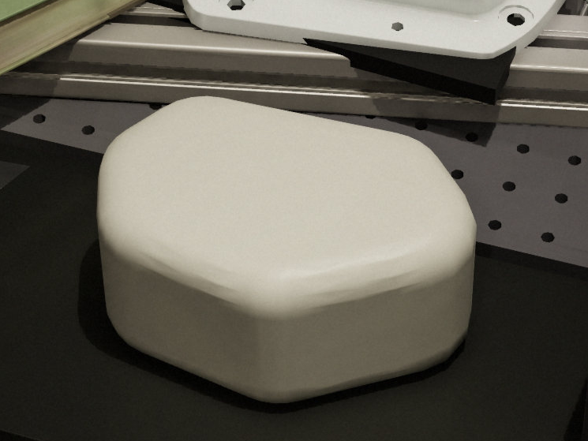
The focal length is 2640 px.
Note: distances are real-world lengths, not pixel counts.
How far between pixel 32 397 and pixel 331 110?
0.212 m

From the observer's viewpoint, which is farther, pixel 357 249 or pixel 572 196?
pixel 572 196

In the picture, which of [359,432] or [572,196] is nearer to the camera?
[359,432]

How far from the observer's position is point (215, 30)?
1.256 metres

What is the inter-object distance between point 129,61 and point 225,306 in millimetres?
185

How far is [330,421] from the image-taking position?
1.167 metres

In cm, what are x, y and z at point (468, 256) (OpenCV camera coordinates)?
(7.5, 1.5, 113.7)

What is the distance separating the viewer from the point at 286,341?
1.131 m

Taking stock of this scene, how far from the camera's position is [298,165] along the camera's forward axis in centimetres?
115.1

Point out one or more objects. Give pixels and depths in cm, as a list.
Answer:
- white rounded block (314, 213): 113.3 cm

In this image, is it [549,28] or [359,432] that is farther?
[549,28]

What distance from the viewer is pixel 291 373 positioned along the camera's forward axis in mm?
1149

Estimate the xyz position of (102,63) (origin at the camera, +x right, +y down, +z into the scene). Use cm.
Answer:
(-9.2, -7.5, 126.6)

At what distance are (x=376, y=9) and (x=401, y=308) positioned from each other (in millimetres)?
181

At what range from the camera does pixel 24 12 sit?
48.02 inches

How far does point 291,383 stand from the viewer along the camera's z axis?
1154 mm

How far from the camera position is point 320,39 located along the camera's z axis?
1.248m

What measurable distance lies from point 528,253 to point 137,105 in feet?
0.684
